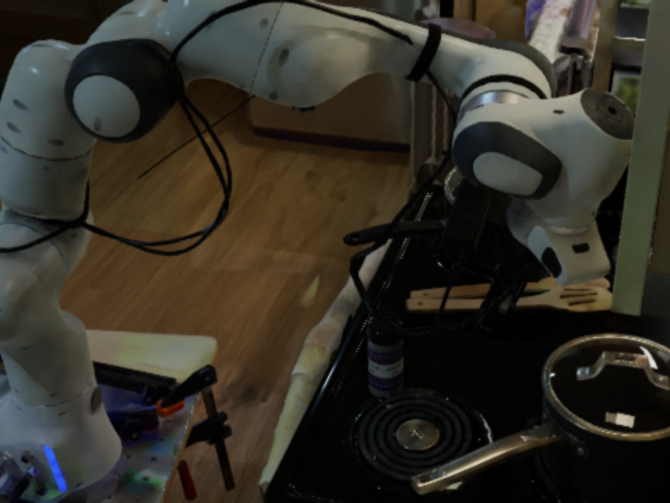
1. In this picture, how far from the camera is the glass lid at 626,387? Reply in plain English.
The depth is 1.11 metres.
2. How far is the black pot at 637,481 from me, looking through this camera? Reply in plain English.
1.10 metres from the camera.
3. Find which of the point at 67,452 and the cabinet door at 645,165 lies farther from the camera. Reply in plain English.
The point at 67,452.
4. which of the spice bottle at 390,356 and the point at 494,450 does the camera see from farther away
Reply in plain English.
The spice bottle at 390,356 is further.
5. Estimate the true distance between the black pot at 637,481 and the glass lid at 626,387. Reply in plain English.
I get 0.10 metres.
